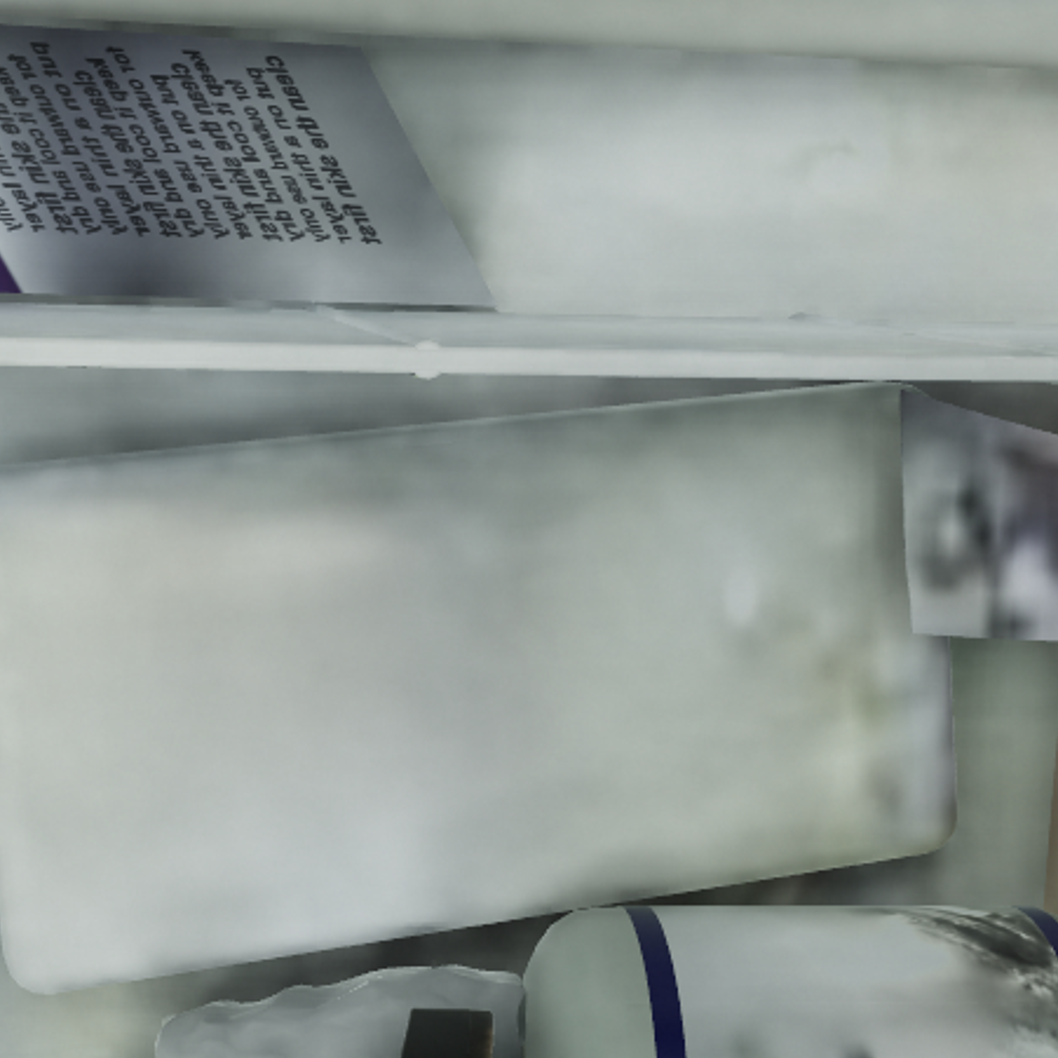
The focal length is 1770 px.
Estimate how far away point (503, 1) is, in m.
0.15
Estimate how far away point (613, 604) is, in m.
0.17
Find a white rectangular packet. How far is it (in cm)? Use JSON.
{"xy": [313, 660], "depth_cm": 16.3}
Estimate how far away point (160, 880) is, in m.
0.16
